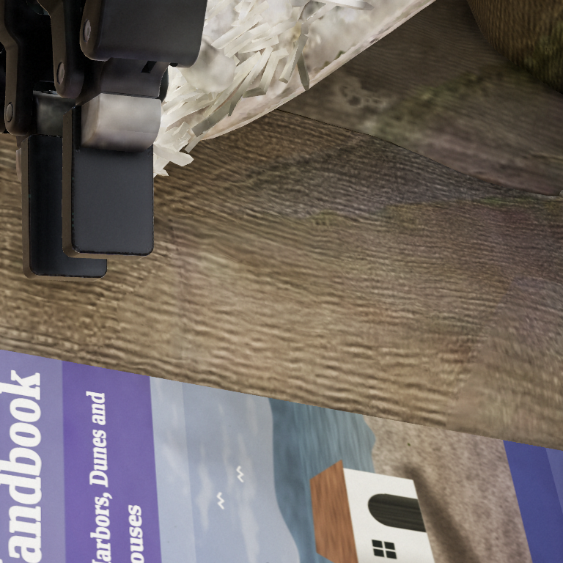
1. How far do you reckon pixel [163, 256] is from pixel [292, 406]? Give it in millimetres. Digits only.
70
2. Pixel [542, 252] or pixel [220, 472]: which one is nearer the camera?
pixel [220, 472]
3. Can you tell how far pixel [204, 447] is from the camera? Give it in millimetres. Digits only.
478
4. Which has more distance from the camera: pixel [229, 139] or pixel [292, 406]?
pixel [229, 139]
